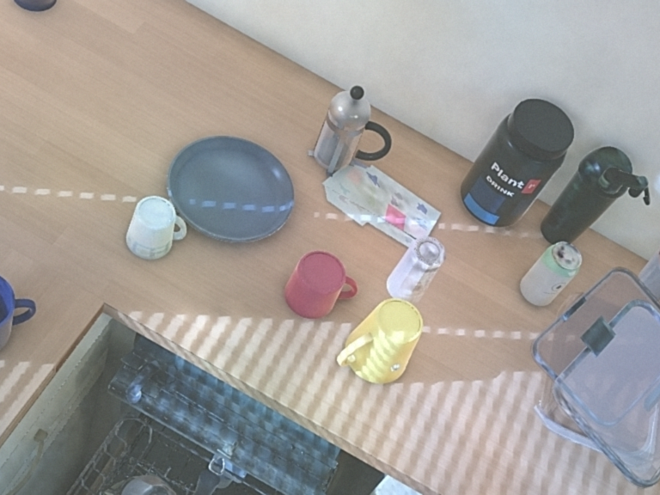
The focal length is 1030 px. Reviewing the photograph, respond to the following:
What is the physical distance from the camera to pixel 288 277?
1.700 metres

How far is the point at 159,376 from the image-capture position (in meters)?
1.617

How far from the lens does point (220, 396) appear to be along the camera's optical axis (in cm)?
161.9

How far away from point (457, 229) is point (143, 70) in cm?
63.5

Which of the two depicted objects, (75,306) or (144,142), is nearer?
(75,306)

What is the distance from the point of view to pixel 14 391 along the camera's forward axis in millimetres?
1471

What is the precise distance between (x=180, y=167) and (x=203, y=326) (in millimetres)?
298

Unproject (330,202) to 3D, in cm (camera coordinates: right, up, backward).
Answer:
(0.1, 7.9, -180.4)

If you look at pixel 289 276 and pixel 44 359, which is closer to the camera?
pixel 44 359

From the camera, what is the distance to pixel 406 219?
5.993 feet

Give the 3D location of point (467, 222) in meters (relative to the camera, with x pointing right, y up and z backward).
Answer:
(0.252, 0.046, -1.869)

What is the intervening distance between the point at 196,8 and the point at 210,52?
11.3cm

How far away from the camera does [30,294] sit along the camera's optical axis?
155.8cm

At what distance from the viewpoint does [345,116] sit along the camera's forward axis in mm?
1723

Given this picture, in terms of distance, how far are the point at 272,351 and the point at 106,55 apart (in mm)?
636

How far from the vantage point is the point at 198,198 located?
1727mm

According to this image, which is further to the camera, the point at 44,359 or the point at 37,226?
the point at 37,226
